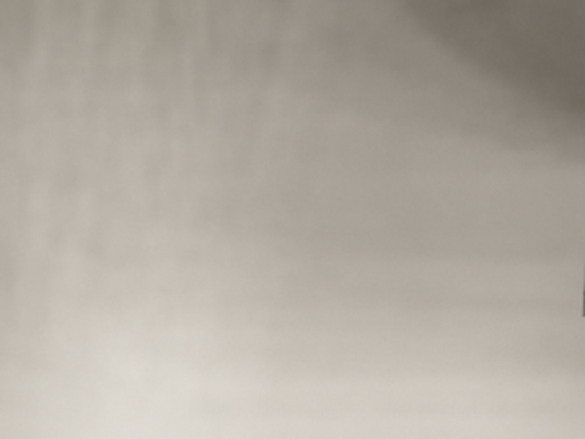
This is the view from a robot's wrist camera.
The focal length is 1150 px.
What distance is there between the point at 388,237 and the point at 41,212? Answer in inches. Answer: Approx. 1.4 inches.
I'd like the distance from the camera to the point at 41,212. Answer in inches. Answer: Approx. 4.5 inches.
how far away is the point at 442,157 from the point at 344,33
Answer in inches. Answer: Approx. 0.6 inches.
Range to the point at 30,147? Answer in inches. Answer: Approx. 4.5 inches.
Give me the range from the camera to the point at 388,237. Answer in inches. Answer: Approx. 4.5 inches.
Camera-to-point at 214,206 range? Answer in inches. Answer: Approx. 4.5 inches.
The point at 344,33 is how far from the camera? Answer in inches. Answer: Approx. 4.5 inches.
